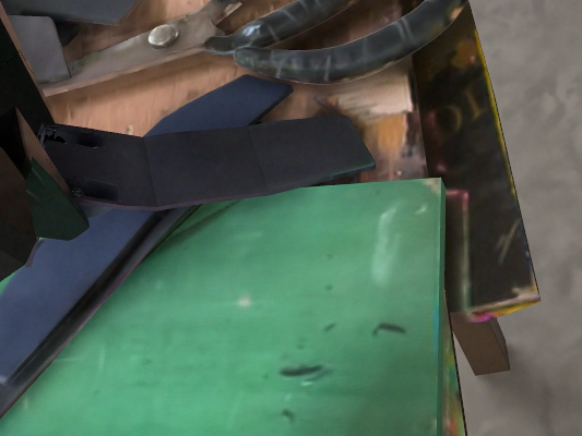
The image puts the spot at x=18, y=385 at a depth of 42.2 cm.
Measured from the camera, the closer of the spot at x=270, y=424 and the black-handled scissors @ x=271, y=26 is the spot at x=270, y=424.
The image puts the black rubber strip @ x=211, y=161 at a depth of 43.7 cm.
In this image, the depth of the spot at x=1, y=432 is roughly 41.7 cm.
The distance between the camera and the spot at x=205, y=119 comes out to 46.9 cm.
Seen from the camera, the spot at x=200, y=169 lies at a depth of 43.3 cm.
